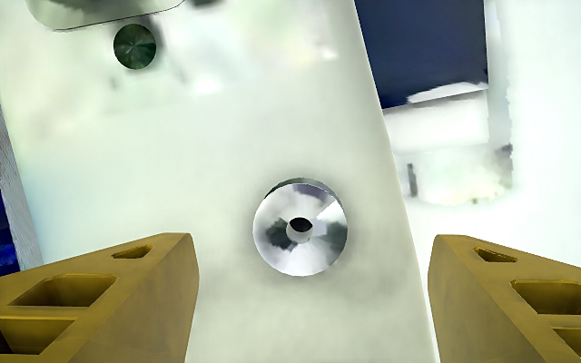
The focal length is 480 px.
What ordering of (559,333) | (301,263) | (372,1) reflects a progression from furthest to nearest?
(372,1) > (301,263) > (559,333)

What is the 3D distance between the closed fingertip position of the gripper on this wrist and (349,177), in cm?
3.3

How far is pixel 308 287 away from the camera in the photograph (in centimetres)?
12.7

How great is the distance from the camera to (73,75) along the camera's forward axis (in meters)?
0.123

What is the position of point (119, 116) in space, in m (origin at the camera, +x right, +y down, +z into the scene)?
(-0.044, -0.017, 0.123)

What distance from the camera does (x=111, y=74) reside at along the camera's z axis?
4.80 inches

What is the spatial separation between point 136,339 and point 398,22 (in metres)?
0.310

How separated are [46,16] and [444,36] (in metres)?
0.275

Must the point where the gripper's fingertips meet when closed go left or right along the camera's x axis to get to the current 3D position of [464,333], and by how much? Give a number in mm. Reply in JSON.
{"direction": "right", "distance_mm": 23}

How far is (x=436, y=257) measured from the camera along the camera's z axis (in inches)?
3.55

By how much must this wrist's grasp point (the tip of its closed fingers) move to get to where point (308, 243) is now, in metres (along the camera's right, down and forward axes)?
(0.000, 0.000, 0.016)

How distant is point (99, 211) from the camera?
0.128m

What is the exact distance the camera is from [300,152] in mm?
121

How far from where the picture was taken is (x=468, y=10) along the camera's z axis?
1.074ft

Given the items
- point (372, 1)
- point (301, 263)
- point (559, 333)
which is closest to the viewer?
point (559, 333)

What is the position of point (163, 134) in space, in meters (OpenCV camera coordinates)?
(-0.032, -0.012, 0.123)

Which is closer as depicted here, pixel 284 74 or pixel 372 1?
pixel 284 74

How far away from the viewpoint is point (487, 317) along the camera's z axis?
6.5 cm

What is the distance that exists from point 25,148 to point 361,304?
9.9 centimetres

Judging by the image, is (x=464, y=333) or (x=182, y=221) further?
(x=182, y=221)

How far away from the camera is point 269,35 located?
0.383ft

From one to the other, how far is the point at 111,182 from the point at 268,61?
52 millimetres

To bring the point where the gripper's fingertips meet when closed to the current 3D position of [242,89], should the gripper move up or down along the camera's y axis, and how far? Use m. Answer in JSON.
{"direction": "up", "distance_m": 0.038}

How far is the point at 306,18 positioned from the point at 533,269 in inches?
2.99

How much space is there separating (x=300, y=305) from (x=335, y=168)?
1.49 inches

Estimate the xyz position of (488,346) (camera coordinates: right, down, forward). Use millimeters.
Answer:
(27, 22, 65)
